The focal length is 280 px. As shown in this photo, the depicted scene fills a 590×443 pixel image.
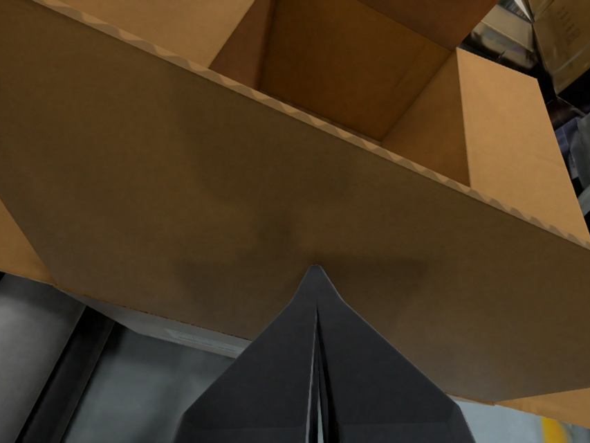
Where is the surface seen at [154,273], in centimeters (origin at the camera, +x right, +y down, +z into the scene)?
(-6.7, 2.5, 14.2)

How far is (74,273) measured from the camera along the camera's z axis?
158 mm

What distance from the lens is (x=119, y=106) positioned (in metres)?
0.074

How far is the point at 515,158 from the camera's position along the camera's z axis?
36.4cm

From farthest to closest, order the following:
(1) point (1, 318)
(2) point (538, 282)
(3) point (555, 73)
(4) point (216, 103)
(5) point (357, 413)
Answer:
(3) point (555, 73) > (1) point (1, 318) > (2) point (538, 282) > (4) point (216, 103) > (5) point (357, 413)

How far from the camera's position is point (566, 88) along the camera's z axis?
0.732m

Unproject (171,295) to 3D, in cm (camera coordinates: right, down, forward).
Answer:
(-6.7, 4.0, 15.9)

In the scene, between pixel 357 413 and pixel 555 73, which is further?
pixel 555 73

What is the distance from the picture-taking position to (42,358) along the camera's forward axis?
231 mm

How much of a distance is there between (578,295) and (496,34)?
141.2cm

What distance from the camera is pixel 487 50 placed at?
3.663ft

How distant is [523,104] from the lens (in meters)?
0.436

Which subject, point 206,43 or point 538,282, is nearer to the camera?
point 538,282

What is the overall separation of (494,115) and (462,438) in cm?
49.4

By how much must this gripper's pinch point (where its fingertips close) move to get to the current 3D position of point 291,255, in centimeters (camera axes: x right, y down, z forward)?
(-1.0, -1.0, -0.6)

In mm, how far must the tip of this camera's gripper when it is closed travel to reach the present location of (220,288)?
53

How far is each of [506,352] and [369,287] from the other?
0.307ft

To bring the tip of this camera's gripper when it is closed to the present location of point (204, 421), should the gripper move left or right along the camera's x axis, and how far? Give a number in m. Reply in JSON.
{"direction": "left", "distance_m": 0.022}

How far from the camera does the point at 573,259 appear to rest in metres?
0.084

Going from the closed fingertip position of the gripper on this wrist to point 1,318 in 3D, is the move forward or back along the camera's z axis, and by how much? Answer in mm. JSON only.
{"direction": "forward", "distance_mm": 96}

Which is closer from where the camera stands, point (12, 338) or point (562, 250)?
point (562, 250)

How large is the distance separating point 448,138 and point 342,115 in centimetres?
30.2

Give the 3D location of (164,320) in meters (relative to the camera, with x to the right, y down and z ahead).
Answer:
(-0.087, 0.066, 0.198)

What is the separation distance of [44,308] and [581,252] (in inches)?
12.64

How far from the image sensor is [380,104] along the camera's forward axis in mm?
604

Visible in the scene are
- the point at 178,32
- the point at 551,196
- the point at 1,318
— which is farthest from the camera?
the point at 551,196

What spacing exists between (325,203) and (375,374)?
49mm
